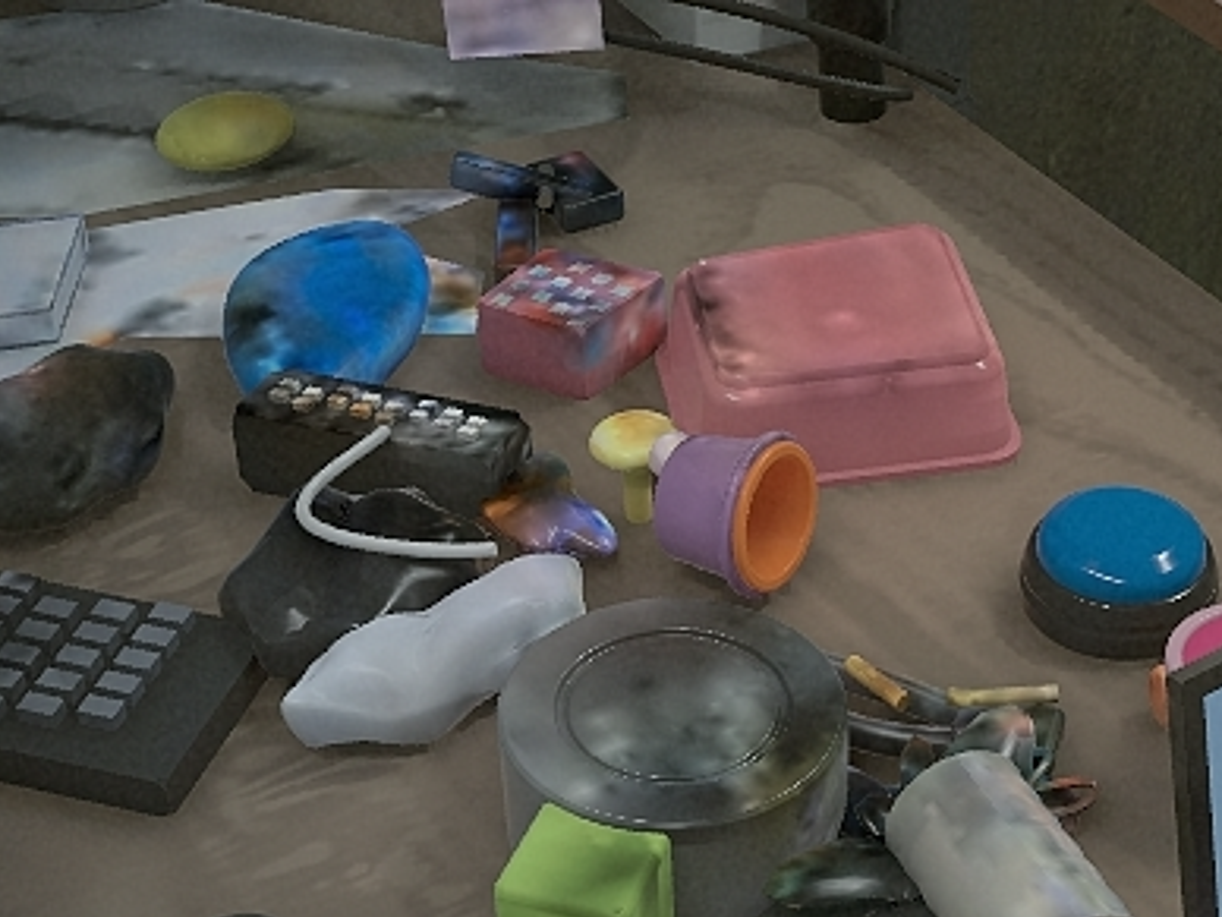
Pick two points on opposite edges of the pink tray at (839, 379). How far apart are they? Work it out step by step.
Real size ~ 16.0 cm
Opposite edges: (665, 393), (995, 338)
Size in pixels = sqrt((995 - 665)**2 + (393 - 338)**2) = 335 px
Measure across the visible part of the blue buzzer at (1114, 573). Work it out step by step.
Real size ~ 8.4 cm
Opposite edges: (1017, 573), (1218, 573)
Size in pixels = 1218 - 1017 = 201 px
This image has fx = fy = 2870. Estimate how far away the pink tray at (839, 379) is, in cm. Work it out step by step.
Depth = focal length * real size / size in pixels = 2870 * 16.0 / 335 = 137.1 cm
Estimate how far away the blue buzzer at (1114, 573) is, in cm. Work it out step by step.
Depth = focal length * real size / size in pixels = 2870 * 8.4 / 201 = 119.9 cm
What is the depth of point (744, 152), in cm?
150.6
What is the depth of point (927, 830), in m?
1.044
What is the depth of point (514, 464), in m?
1.243
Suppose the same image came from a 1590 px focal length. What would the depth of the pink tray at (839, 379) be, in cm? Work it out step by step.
Depth = focal length * real size / size in pixels = 1590 * 16.0 / 335 = 75.9 cm
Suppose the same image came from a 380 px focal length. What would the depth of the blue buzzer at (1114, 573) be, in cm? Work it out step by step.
Depth = focal length * real size / size in pixels = 380 * 8.4 / 201 = 15.9 cm
